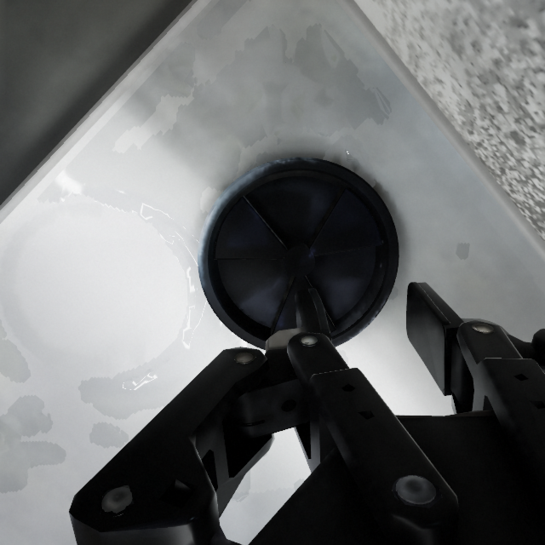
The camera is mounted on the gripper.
What's the camera's distance to the point at (53, 521)? Roughly is fine. Say it as you would aloud. twenty-four centimetres
What's the camera's distance to the black sink stopper seen at (272, 225)? Roughly is fine. Say it as you would aloud. twenty-one centimetres
What's the camera's distance to the point at (352, 52)? Roughly is fine. Say it as you would aloud. nineteen centimetres
